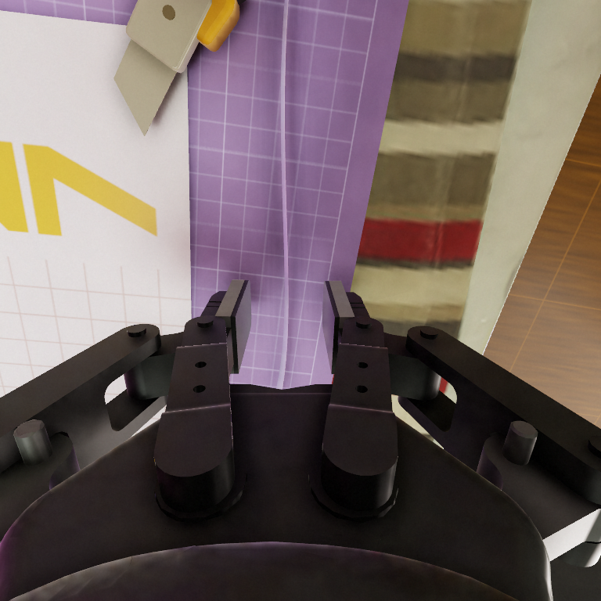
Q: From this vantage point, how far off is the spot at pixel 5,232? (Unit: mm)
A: Around 159 millimeters.
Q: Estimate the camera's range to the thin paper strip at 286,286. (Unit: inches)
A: Approximately 6.3 inches.
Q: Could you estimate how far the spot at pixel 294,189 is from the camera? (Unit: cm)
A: I'd say 15.5 centimeters.
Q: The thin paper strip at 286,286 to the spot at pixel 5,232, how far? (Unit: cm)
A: It comes to 12.0 centimeters.
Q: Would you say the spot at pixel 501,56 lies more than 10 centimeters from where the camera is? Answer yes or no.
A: yes
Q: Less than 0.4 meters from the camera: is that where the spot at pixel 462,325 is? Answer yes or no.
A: yes
